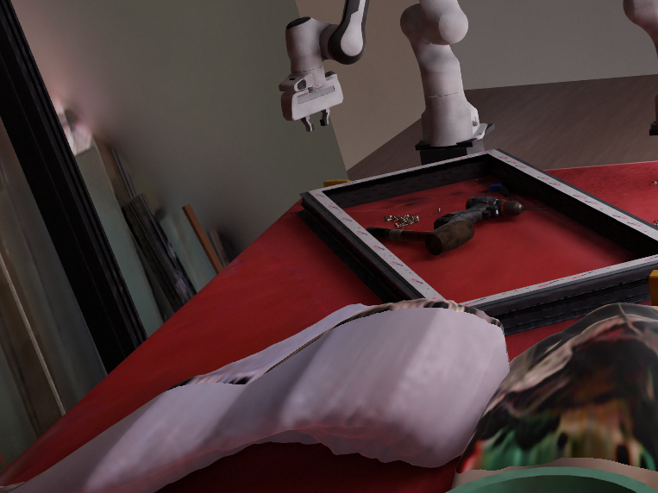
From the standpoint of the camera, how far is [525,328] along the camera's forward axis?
2.631m

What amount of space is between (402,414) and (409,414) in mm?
12

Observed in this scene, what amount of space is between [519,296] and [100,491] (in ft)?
3.145

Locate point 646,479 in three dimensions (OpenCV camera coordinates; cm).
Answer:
(41.8, 30.7, 185.6)

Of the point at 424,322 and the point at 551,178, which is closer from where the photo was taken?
the point at 424,322

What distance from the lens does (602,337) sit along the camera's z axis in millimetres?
2351

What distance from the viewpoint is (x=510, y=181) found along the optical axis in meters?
3.610

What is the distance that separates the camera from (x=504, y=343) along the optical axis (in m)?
2.330

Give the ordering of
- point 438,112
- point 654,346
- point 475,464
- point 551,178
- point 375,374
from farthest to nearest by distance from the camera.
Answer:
point 438,112 > point 551,178 > point 654,346 > point 375,374 > point 475,464

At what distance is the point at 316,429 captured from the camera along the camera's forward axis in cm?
221.8

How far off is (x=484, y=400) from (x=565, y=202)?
116.1 cm

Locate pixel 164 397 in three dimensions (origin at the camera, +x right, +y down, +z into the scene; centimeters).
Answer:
(-24.8, 22.8, 212.0)

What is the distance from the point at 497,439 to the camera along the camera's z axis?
2.037m

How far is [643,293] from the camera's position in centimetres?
268.5

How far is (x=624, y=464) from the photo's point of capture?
1893 mm

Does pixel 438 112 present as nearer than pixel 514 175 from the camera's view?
No

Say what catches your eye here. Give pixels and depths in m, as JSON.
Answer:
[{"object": "pale bulging wrap", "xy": [402, 396], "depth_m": 2.101}, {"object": "mallet", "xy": [441, 235], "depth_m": 3.131}]

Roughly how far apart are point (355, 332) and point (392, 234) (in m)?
1.148
